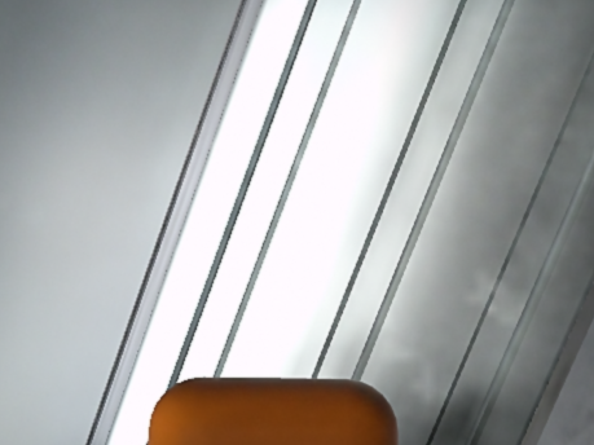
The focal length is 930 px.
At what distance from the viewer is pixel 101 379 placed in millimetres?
213

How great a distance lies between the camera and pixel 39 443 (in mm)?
217

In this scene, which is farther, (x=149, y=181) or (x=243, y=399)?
(x=149, y=181)

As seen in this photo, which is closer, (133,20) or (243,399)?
(243,399)

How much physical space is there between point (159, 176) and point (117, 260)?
0.02 metres

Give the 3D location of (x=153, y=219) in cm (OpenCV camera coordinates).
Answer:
(-3.2, -0.1, 20.5)

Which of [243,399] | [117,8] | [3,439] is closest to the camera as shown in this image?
[243,399]

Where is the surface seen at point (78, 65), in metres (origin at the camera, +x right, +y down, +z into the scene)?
(-0.047, -0.034, 0.200)

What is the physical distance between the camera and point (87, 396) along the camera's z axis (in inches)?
8.44

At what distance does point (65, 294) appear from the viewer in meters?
0.21

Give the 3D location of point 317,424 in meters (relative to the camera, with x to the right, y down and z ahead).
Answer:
(0.002, 0.018, 0.085)

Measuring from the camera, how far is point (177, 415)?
86 millimetres

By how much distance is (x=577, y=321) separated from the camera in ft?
0.71

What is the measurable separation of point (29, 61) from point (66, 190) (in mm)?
29

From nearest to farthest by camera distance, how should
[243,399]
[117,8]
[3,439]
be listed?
[243,399]
[117,8]
[3,439]

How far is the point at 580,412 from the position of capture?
8.38 inches

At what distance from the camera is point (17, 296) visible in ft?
0.69

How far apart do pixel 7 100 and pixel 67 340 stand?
0.06m

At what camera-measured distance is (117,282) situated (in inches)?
8.22

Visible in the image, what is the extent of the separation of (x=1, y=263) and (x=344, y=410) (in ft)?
0.47

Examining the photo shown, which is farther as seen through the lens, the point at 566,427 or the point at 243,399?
the point at 566,427

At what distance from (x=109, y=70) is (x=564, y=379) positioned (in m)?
0.12

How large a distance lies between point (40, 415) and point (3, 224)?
4.6 centimetres
